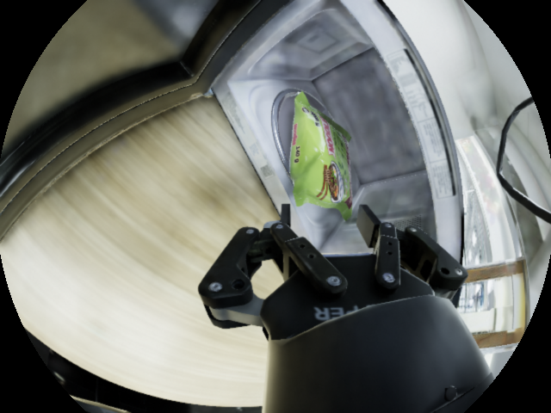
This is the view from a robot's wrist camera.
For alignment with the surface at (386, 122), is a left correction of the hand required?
Nope.
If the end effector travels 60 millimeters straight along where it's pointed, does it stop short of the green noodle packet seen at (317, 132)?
Yep.
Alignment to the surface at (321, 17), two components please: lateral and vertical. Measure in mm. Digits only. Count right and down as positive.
+8, -225
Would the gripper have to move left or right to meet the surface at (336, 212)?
right
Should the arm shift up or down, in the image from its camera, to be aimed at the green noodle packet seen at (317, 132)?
up
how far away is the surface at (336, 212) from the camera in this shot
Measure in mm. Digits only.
345
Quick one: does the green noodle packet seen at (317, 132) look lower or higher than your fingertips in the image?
Higher.
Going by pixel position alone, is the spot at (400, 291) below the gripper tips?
Yep.
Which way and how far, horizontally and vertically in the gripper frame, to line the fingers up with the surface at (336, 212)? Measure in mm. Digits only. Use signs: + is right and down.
+58, +76
